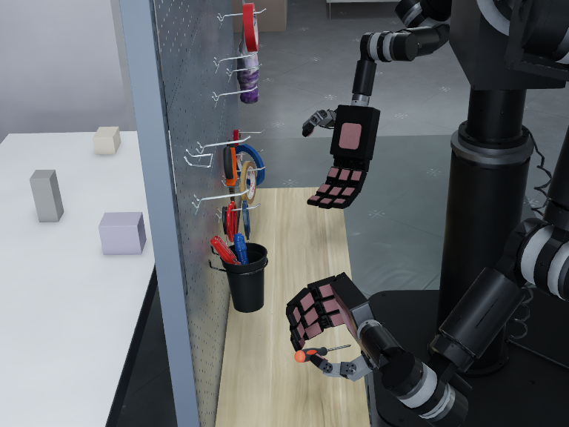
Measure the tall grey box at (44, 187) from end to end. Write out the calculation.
Real span ≈ 13.5 cm
Opposite edges: (41, 169), (52, 222)
Span in the image = √((52 − 41)² + (222 − 169)²) = 54 px
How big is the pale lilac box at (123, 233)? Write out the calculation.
Real span ≈ 11.2 cm
Opposite edges: (99, 233), (145, 233)
Span in the image = 145 − 99 = 46 px
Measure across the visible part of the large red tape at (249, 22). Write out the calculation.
Real span ≈ 10.9 cm
Opposite edges: (248, 3), (252, 51)
Span in the image = √((252 − 248)² + (51 − 3)²) = 48 px
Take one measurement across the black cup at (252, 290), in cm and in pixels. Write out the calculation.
Real span ≈ 6.6 cm
Opposite edges: (231, 293), (264, 289)
Span in the image = √((264 − 231)² + (293 − 289)²) = 33 px
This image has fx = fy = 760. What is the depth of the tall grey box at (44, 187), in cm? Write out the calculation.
Distance = focal length × real span ÷ span in the image = 760 × 13.5 ÷ 54 = 190.0 cm
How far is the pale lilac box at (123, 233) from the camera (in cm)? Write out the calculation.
Distance = focal length × real span ÷ span in the image = 760 × 11.2 ÷ 46 = 185.0 cm
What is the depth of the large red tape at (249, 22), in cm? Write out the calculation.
Distance = focal length × real span ÷ span in the image = 760 × 10.9 ÷ 48 = 172.6 cm
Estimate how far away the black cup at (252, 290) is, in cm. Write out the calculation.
Distance = focal length × real span ÷ span in the image = 760 × 6.6 ÷ 33 = 152.0 cm
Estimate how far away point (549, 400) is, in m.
1.794
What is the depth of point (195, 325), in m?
1.258
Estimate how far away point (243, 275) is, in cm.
145.3
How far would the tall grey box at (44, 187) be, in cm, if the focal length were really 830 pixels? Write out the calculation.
Distance = focal length × real span ÷ span in the image = 830 × 13.5 ÷ 54 = 207.5 cm
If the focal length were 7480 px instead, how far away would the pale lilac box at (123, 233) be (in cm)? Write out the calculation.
Distance = focal length × real span ÷ span in the image = 7480 × 11.2 ÷ 46 = 1821.2 cm
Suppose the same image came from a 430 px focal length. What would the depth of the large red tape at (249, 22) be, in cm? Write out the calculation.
Distance = focal length × real span ÷ span in the image = 430 × 10.9 ÷ 48 = 97.6 cm
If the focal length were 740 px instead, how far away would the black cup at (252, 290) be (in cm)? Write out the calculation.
Distance = focal length × real span ÷ span in the image = 740 × 6.6 ÷ 33 = 148.0 cm
